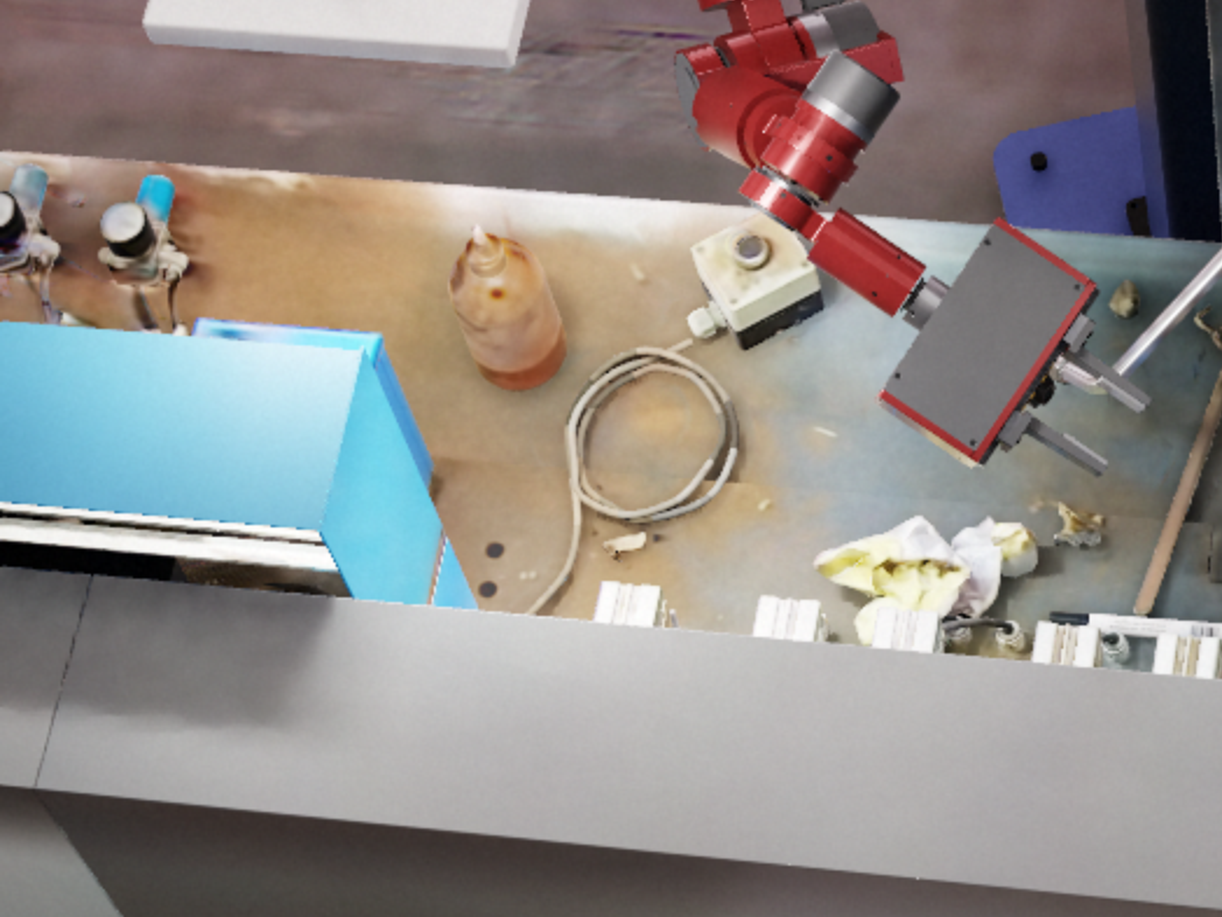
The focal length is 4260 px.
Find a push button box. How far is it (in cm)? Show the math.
Location: (752, 255)
Edge pixels: (720, 233), (771, 335)
Size in pixels = √((771 - 720)² + (335 - 233)²) = 114 px
True size ≈ 9.0 cm
Distance from the camera = focal length · true size / size in pixels = 4260 · 9.0 / 114 = 336.3 cm
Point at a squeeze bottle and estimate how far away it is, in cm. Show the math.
Location: (511, 355)
Edge pixels: (464, 331), (552, 300)
Size in pixels = √((552 - 464)² + (331 - 300)²) = 93 px
True size ≈ 7.3 cm
Distance from the camera = focal length · true size / size in pixels = 4260 · 7.3 / 93 = 334.4 cm
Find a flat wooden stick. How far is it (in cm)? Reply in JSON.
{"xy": [1204, 446], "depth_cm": 327.4}
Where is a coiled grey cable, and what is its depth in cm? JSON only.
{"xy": [572, 439], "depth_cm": 331.7}
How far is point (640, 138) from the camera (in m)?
4.16
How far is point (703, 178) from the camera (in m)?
4.12
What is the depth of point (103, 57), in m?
4.27
